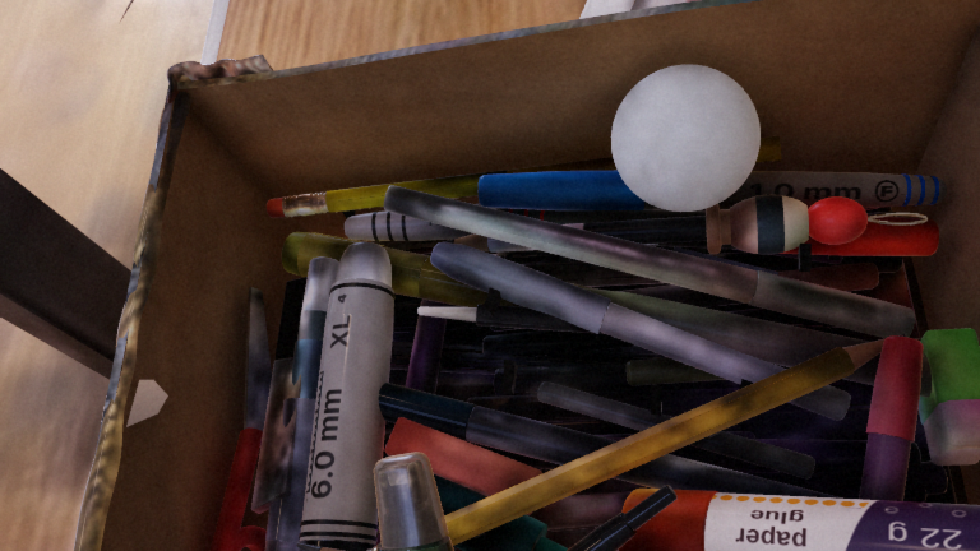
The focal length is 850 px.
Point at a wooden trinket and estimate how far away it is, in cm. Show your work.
Pixel: (768, 218)
Edge pixels: (742, 200), (749, 252)
Apparent span = √((749 − 742)² + (252 − 200)²) = 52 px
Real span ≈ 1.5 cm
Depth = focal length × real span ÷ apparent span = 850 × 1.5 ÷ 52 = 24.5 cm
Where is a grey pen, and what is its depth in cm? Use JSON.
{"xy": [602, 311], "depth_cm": 24.3}
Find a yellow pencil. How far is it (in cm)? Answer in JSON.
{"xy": [572, 473], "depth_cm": 21.6}
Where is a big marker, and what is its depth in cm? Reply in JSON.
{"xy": [348, 494], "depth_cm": 22.9}
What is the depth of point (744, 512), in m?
0.20
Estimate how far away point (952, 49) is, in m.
0.23
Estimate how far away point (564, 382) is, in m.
0.26
